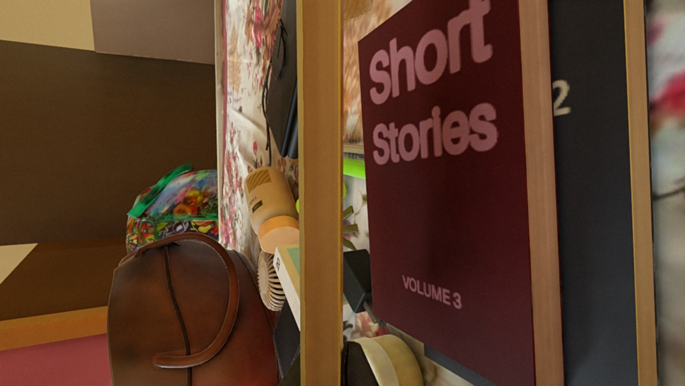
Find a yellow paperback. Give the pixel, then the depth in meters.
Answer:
(314, 239), 0.068 meters

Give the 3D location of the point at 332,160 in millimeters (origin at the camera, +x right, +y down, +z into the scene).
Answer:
(-2, -6, 66)

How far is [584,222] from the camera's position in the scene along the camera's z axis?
0.453 ft

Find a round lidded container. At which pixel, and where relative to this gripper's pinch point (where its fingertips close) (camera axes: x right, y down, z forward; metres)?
(395,349), offset (0.040, 0.065, 0.160)

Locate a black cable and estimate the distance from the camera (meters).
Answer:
(268,138), 0.526 meters

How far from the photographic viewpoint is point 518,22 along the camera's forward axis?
0.136m

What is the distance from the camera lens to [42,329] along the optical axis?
1.269 meters

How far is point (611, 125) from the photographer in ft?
0.419

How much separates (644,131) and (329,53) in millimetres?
127

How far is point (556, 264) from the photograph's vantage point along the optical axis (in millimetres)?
147

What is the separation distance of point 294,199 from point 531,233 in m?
0.347

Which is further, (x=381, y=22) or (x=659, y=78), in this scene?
(x=381, y=22)

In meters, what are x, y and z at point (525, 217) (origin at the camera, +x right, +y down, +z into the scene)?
(0.069, 0.009, 0.138)

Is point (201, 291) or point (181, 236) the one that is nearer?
point (201, 291)

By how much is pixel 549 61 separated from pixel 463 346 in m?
0.130

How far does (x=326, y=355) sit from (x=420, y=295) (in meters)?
0.139

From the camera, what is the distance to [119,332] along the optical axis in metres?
0.446

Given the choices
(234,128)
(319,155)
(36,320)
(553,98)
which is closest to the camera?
(319,155)

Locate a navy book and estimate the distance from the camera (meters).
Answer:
[623, 199], 0.126 meters

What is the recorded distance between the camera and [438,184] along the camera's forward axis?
0.591ft

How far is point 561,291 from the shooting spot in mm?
147
